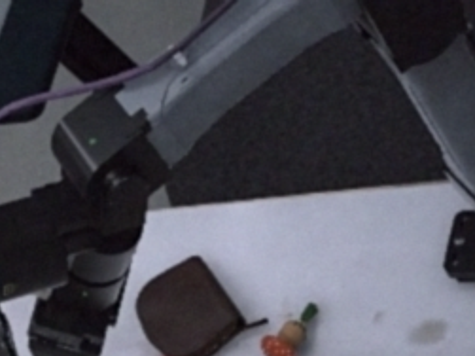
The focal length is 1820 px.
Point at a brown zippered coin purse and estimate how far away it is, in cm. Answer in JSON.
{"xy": [193, 324], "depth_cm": 177.9}
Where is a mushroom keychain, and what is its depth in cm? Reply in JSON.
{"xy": [288, 343], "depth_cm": 171.7}
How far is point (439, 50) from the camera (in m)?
1.359
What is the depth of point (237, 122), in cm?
219.1
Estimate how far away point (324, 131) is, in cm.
211.8
